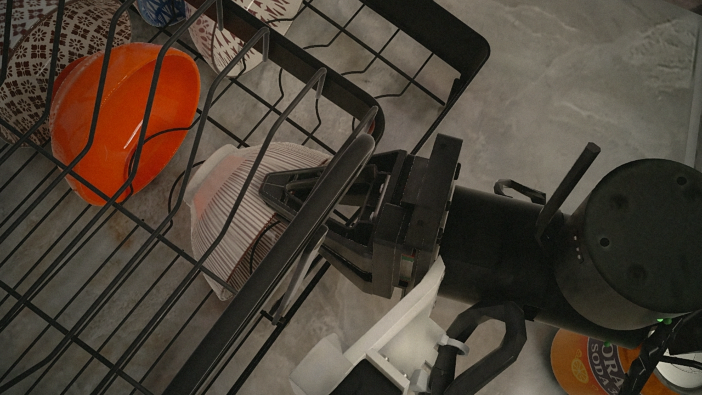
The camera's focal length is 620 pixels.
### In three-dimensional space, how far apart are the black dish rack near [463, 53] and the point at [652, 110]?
About 200 mm

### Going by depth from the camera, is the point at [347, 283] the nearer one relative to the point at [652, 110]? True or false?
True

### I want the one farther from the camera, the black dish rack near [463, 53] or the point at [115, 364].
The black dish rack near [463, 53]

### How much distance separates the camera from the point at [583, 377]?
About 420 mm

